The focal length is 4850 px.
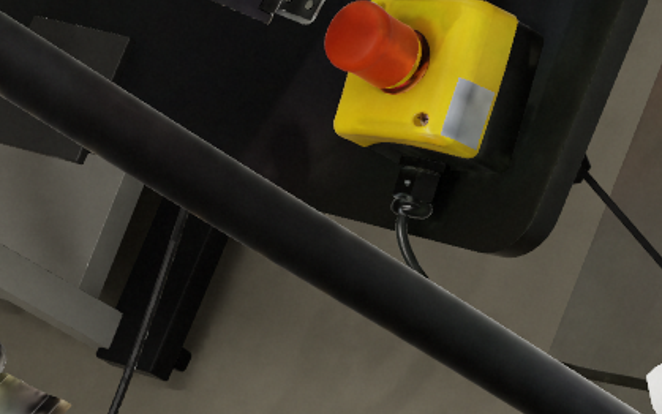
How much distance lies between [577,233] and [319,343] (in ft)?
0.769

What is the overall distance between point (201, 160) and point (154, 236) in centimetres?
182.3

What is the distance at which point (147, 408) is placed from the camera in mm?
3740

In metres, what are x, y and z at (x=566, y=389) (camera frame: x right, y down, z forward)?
(0.101, 0.078, 2.086)

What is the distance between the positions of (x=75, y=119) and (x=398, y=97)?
58.8 cm

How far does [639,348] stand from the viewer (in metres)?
3.469

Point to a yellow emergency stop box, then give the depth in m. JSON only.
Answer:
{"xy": [460, 57], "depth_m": 2.424}

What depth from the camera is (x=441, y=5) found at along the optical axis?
243.7 centimetres

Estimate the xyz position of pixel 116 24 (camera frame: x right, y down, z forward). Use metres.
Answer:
(-0.118, -0.100, 2.667)

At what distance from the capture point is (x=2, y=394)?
2273 mm

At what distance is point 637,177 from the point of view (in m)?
3.532

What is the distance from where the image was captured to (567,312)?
3.522 metres

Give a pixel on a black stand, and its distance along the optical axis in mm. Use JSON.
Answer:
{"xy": [128, 146], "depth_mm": 1879}

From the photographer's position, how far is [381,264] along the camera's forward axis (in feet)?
6.534

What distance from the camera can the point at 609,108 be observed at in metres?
3.575
